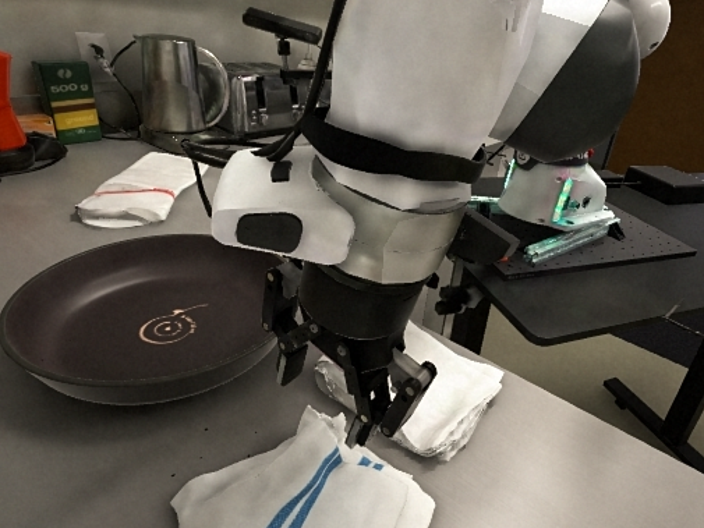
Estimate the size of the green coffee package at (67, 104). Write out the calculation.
True size ≈ 18.7 cm
Edge pixels: (59, 60), (74, 143)
Size in the image = sqrt((74 - 59)^2 + (143 - 60)^2) = 84 px
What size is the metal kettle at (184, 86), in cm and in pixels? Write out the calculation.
True size ≈ 22.7 cm
Edge pixels: (178, 36), (190, 132)
Size in the image = sqrt((190 - 178)^2 + (132 - 36)^2) = 97 px
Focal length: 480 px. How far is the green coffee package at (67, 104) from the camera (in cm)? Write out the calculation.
Depth = focal length * true size / size in the image = 480 * 18.7 / 84 = 106.9 cm
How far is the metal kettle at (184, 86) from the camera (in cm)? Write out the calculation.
Depth = focal length * true size / size in the image = 480 * 22.7 / 97 = 112.3 cm
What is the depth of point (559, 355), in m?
2.161
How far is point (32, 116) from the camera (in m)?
1.075
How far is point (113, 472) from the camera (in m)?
0.424
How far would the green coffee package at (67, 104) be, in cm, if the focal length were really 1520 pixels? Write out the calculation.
Depth = focal length * true size / size in the image = 1520 * 18.7 / 84 = 338.4 cm
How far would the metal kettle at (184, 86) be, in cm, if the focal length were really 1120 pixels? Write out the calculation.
Depth = focal length * true size / size in the image = 1120 * 22.7 / 97 = 262.1 cm
